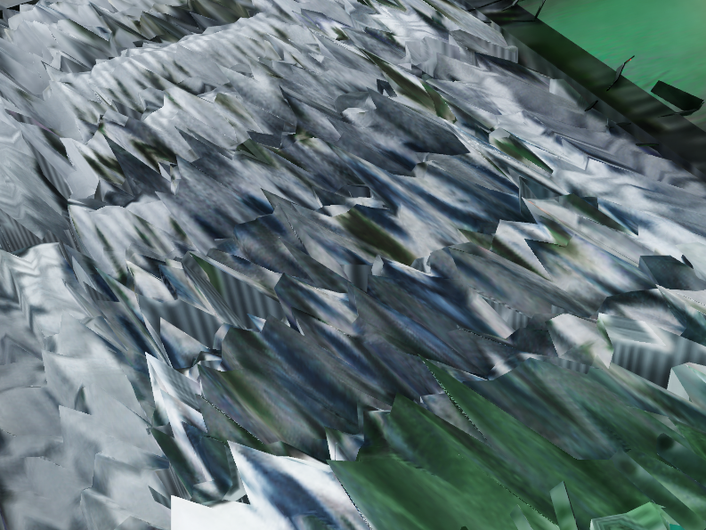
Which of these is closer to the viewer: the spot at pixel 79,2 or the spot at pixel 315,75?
the spot at pixel 315,75
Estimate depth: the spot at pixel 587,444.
about 254 mm
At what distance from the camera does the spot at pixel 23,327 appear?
about 322 mm
